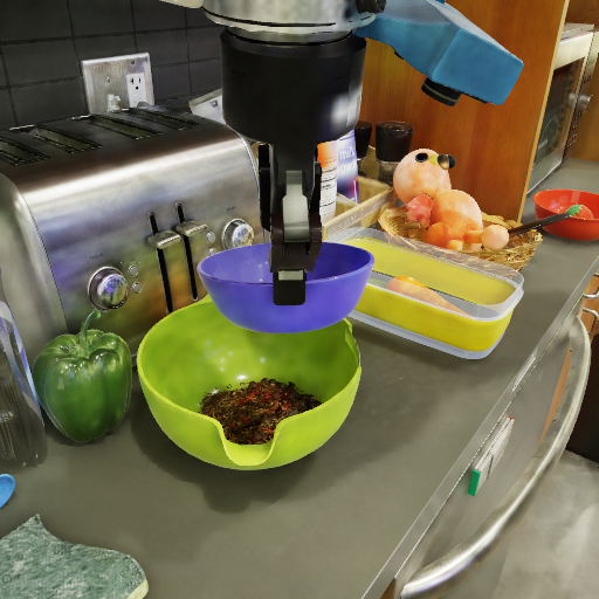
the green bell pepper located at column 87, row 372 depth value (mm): 475
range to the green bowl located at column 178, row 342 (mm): 544
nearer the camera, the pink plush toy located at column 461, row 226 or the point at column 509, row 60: point at column 509, row 60
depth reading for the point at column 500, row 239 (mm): 696
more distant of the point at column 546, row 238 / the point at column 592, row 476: point at column 592, row 476
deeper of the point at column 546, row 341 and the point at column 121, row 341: point at column 546, row 341
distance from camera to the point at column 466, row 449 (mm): 521
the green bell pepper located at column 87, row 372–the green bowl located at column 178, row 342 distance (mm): 94
